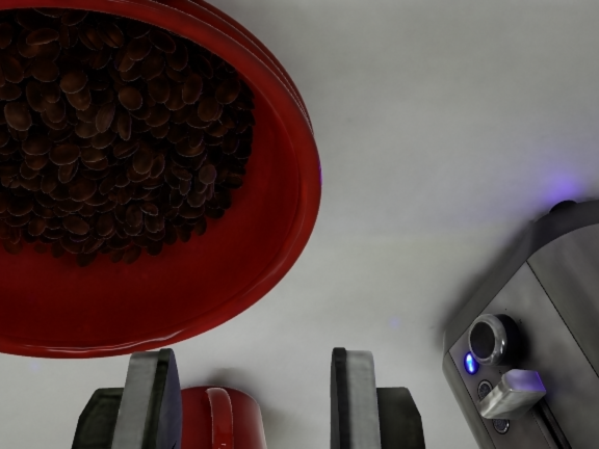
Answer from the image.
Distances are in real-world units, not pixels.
**Question:** So how far is the point at (75,68) from the point at (573,370)?
**Answer:** 0.258 metres

**Question:** So how far is the point at (107,179) from the point at (225,103)?
**Answer:** 0.053 metres

**Question:** So how far is the point at (382,59) from the point at (98,164)?
**Answer:** 0.123 metres

**Question:** Which has the lower depth value, the point at (75,68) or the point at (573,370)?
**Answer:** the point at (75,68)

